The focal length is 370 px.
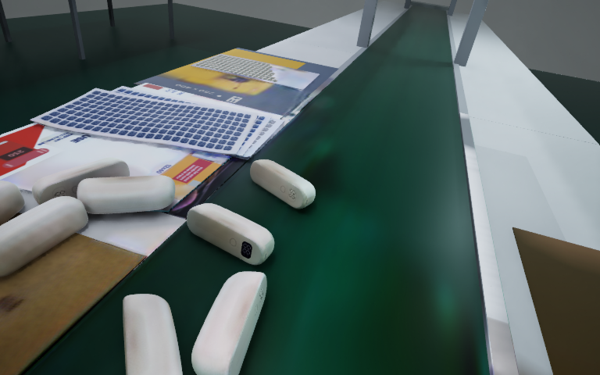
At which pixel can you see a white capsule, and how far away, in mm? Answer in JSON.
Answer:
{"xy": [149, 333], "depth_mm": 284}

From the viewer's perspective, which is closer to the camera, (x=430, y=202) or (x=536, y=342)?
(x=536, y=342)

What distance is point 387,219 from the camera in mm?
514

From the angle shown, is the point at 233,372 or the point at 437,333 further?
the point at 437,333

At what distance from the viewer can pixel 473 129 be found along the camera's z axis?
87.0 cm

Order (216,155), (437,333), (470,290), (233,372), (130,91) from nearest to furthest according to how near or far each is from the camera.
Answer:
(233,372), (437,333), (470,290), (216,155), (130,91)

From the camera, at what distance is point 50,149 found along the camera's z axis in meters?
0.550

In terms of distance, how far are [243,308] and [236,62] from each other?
935 millimetres

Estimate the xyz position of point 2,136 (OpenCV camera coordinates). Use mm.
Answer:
(-453, -78, 566)

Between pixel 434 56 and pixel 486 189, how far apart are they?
116.7 centimetres

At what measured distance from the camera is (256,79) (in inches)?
38.68

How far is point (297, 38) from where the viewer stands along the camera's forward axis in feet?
5.127

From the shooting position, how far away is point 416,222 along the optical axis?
0.516 metres

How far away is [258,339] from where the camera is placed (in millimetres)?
330

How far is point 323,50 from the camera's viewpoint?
4.677ft

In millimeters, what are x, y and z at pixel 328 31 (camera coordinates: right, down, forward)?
(140, -764, 1819)

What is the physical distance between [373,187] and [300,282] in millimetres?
244

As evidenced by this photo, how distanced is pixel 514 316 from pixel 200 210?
0.355 metres

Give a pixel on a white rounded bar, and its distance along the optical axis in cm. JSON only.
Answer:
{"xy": [226, 337], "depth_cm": 28.7}
